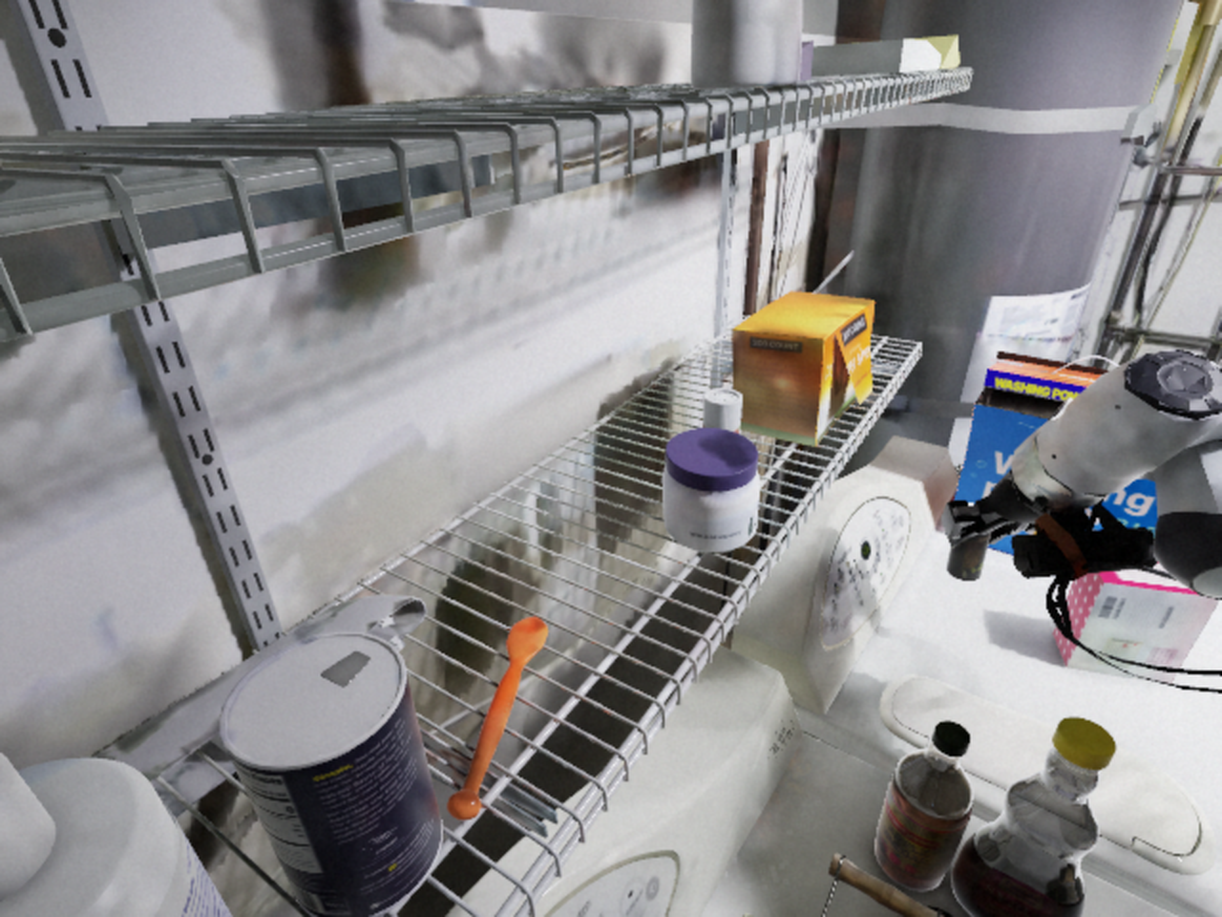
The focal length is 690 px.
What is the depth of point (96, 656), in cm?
47.0
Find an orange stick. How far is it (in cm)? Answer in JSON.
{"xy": [533, 635], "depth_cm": 54.3}
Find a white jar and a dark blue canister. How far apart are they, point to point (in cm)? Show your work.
White jar: at (734, 509), depth ≈ 61.6 cm
Dark blue canister: at (361, 747), depth ≈ 31.2 cm
Gap in the image plane ≈ 24.0 cm
Depth gap = 61.6 − 31.2 = 30.4 cm
Distance = √(gap in the image plane² + depth gap²) = √(24.0² + 30.4²) = 38.7 cm
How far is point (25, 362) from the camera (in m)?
0.396
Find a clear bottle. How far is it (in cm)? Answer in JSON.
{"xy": [1035, 822], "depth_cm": 56.7}
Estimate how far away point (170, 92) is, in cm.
42.3
